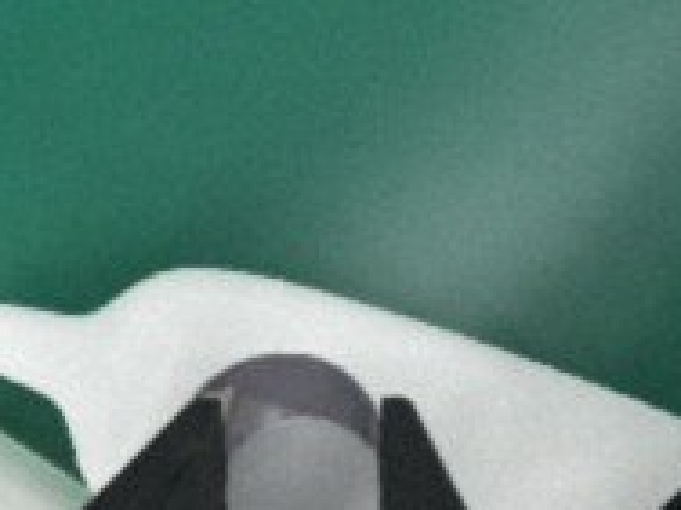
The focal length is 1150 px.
### Estimate depth: the spot at column 302, row 464. Give it in centimetres. Roughly is fine.
13

### is the spot at column 172, row 396 closer than 6 cm to the camera
Reply YES or NO.
NO.

### 20 cm — is the spot at column 570, row 468 closer than that to the camera? Reply YES or NO.
YES.

### Where along the depth axis is the spot at column 425, row 370, counting from the camera? Give it in centimetres. Roughly is fine.
15

### how about the spot at column 273, row 330, is it farther than 8.4 cm from the camera
Reply YES or NO.
YES.

### Quick one: depth of the spot at column 324, row 446? Give it in centimetres. Roughly is fine.
13

### Could you check if the spot at column 208, row 356 is closer to the camera than 9 cm? Reply YES or NO.
NO.

